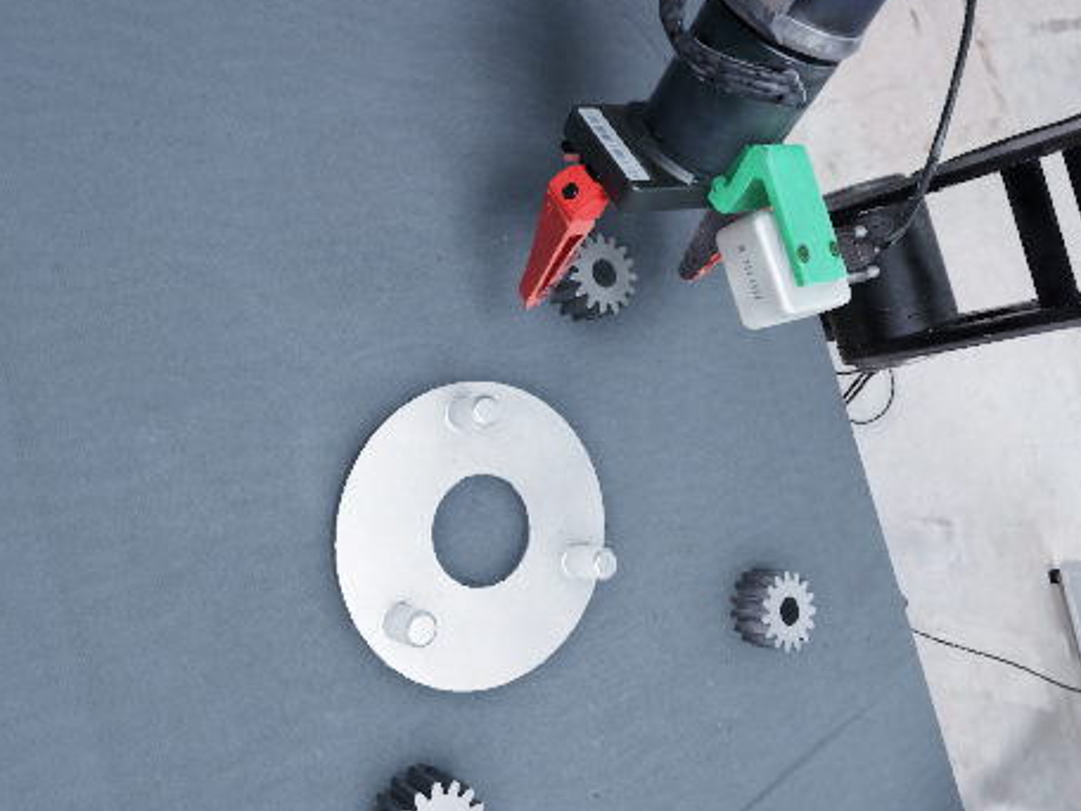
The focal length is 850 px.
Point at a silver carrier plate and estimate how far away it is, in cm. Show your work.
Pixel: (544, 582)
Edge pixels: (362, 641), (573, 430)
Span in the image = √((573 - 362)² + (641 - 430)²) = 298 px
Physical span ≈ 13.7 cm
Distance from the camera = focal length × physical span / span in the image = 850 × 13.7 / 298 = 39.1 cm
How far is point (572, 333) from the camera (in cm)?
45.0
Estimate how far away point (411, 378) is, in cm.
39.5
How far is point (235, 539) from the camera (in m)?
0.340
